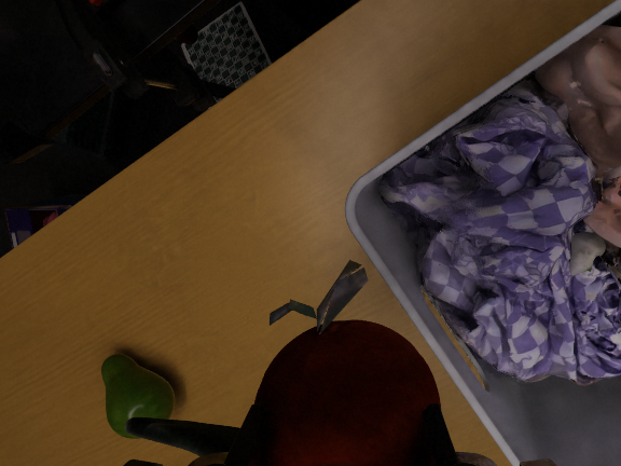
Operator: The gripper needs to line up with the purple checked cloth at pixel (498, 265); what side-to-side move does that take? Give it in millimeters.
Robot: Close to 98 millimeters to the right.
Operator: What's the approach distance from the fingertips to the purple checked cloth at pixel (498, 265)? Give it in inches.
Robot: About 5.7 inches along the axis.
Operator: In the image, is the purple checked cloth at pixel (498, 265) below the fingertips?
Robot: No.
